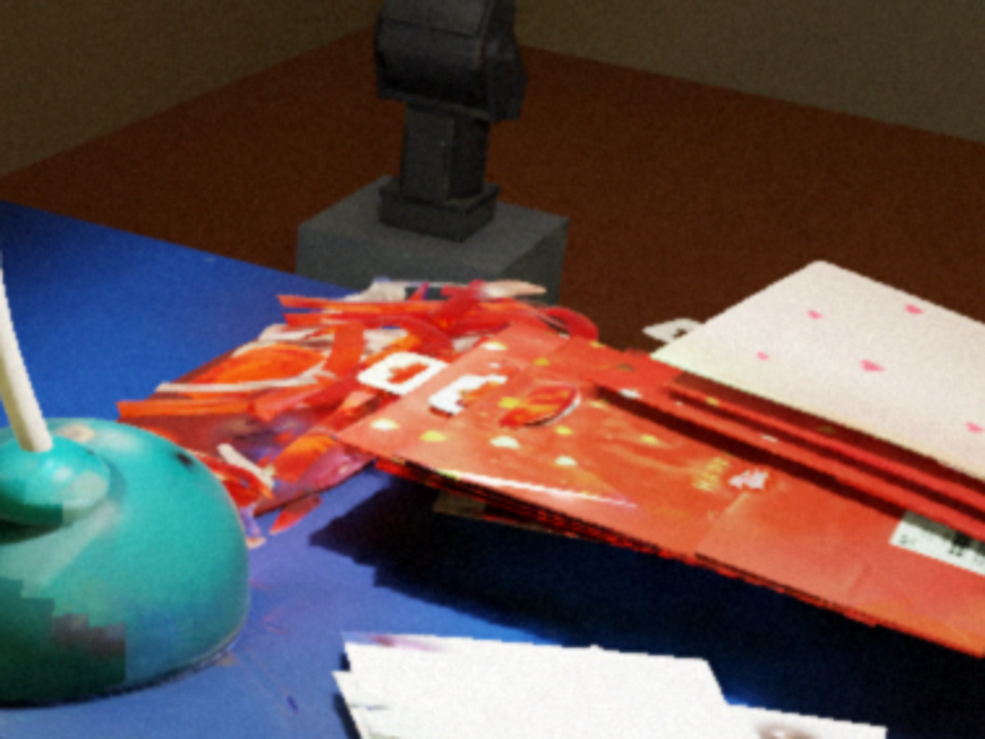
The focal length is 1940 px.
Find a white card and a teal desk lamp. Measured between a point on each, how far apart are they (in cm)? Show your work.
White card: pixel (670, 708), depth ~ 76.2 cm
Teal desk lamp: pixel (131, 565), depth ~ 73.4 cm
Difference in the image plane ~ 21.4 cm
Depth difference = 76.2 - 73.4 = 2.8 cm
Total distance = sqrt(difference in the image plane**2 + depth difference**2) = sqrt(21.4**2 + 2.8**2) = 21.6 cm
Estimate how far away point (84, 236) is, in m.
1.190
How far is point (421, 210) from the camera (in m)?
1.266
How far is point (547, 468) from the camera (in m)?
0.828
